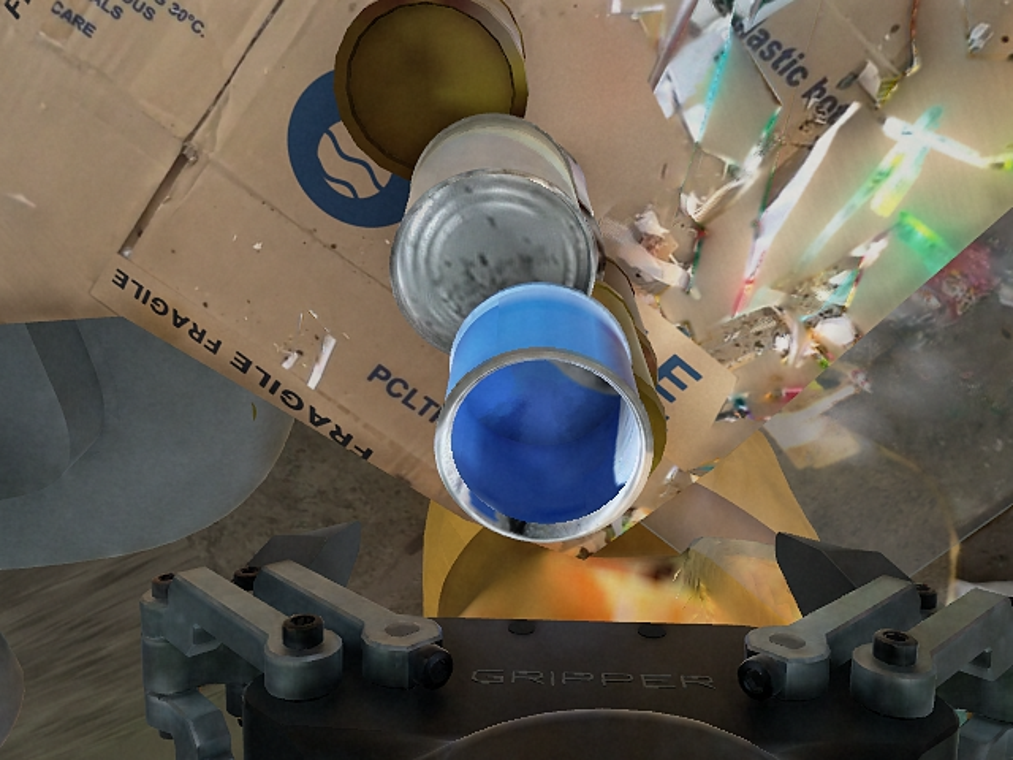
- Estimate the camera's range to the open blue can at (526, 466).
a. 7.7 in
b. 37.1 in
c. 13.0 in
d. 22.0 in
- c. 13.0 in
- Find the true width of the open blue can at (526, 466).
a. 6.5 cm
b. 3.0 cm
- a. 6.5 cm
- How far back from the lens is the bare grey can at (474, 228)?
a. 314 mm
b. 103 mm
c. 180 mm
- a. 314 mm
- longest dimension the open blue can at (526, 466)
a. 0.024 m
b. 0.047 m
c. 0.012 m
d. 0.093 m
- d. 0.093 m
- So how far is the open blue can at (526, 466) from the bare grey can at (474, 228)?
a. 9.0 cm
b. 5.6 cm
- a. 9.0 cm
